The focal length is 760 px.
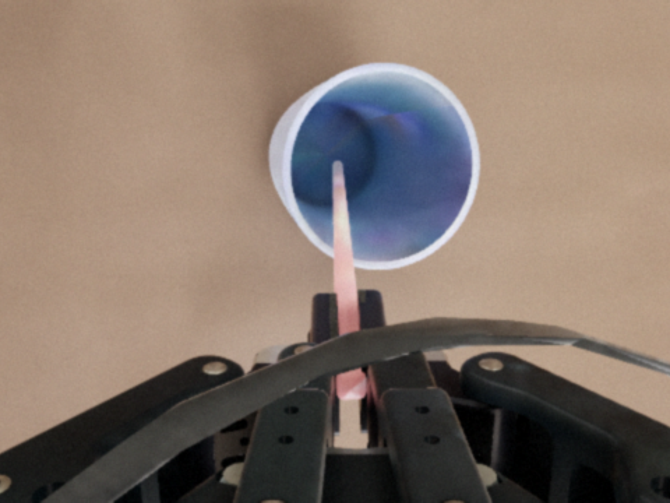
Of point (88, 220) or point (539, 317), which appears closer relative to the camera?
point (88, 220)

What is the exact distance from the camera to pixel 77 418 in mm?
133

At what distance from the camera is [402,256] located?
30.2 centimetres

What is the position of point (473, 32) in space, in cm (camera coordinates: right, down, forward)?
(7.4, -11.6, 40.3)

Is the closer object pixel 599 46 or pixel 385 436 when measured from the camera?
pixel 385 436

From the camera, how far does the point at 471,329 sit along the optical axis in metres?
0.064

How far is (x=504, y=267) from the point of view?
0.428m

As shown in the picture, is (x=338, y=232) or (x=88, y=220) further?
(x=88, y=220)

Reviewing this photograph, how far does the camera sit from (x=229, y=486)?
4.63 inches

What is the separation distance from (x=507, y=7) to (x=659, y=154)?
0.127m

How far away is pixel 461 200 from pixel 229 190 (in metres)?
0.130

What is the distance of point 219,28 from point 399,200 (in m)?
0.122

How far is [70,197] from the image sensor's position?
36.4cm

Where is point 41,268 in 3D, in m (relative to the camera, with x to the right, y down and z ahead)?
(-0.142, 0.008, 0.365)

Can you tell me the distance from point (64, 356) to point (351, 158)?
17.4 cm

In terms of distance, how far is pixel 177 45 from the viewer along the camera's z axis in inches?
14.40

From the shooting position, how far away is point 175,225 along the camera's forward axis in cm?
37.8

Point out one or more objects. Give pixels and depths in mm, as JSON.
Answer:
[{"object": "blue cup", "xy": [426, 166], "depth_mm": 339}]
